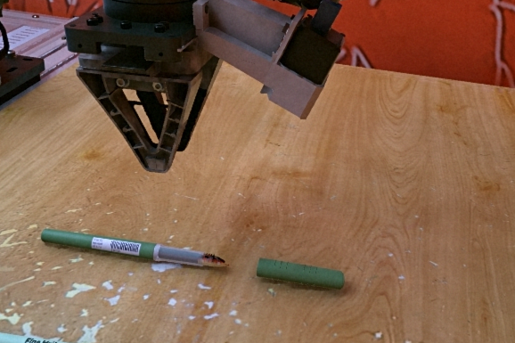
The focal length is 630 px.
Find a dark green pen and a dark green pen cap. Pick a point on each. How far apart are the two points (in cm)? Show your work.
Dark green pen: pixel (165, 254), depth ~ 42.1 cm
Dark green pen cap: pixel (275, 271), depth ~ 41.5 cm
Difference in the image plane ~ 7.4 cm
Depth difference = 42.1 - 41.5 = 0.6 cm
Distance = sqrt(difference in the image plane**2 + depth difference**2) = sqrt(7.4**2 + 0.6**2) = 7.4 cm
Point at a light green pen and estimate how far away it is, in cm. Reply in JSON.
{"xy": [10, 340], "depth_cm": 33.9}
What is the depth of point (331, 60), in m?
0.363
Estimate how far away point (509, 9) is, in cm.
81.8
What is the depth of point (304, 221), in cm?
49.1
